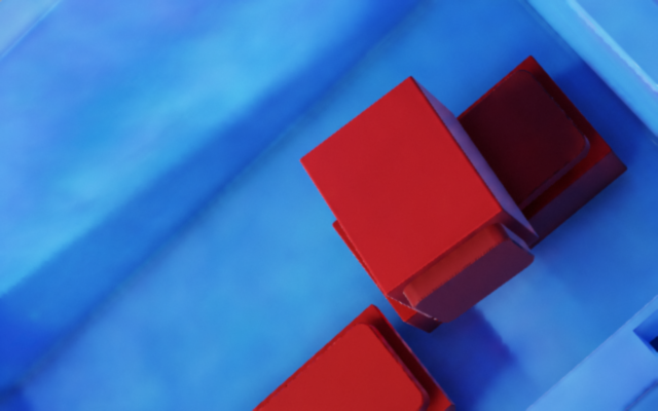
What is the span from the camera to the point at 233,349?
43.2 cm

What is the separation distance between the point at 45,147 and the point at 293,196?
0.264 feet

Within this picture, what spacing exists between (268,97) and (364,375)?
0.078 meters

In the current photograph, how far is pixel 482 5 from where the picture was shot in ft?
1.403

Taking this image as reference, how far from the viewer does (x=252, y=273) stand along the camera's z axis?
1.427 ft

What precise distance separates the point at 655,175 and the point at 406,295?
78 mm

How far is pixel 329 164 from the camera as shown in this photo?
0.372 meters

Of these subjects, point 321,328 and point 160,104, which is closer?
point 160,104

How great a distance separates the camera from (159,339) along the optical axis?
17.35 inches

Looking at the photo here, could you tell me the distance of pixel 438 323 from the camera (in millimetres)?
411

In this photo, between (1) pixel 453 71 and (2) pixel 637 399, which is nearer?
(2) pixel 637 399

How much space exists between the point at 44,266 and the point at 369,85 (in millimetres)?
96

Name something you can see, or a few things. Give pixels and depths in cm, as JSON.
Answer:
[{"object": "small red toy brick", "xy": [407, 237], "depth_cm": 36.1}]

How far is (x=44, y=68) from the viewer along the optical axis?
1.167 ft

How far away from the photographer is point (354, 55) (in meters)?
0.432

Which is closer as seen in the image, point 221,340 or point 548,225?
point 548,225

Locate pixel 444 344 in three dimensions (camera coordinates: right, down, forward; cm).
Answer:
(2.9, 3.5, 41.1)

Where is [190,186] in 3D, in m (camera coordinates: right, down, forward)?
(-0.036, -0.005, 0.431)
